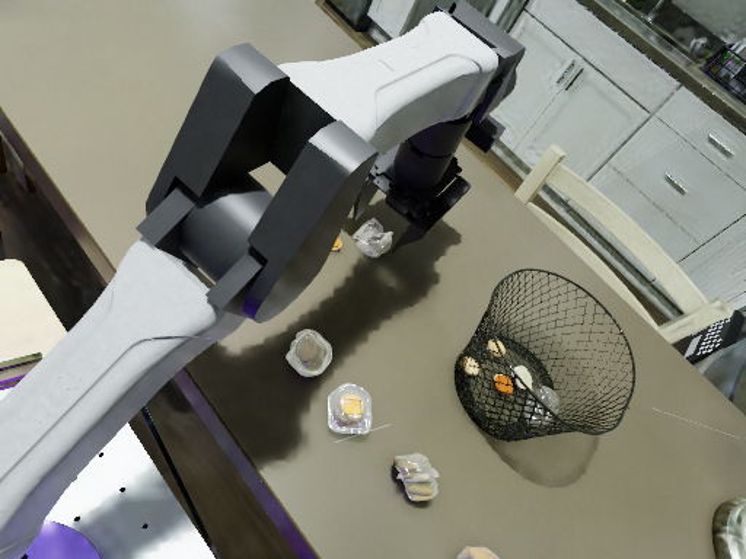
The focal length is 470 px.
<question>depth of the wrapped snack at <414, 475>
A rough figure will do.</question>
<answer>41 cm</answer>
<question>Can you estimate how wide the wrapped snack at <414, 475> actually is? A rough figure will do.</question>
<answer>3 cm</answer>
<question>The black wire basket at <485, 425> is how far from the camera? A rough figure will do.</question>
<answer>51 cm</answer>
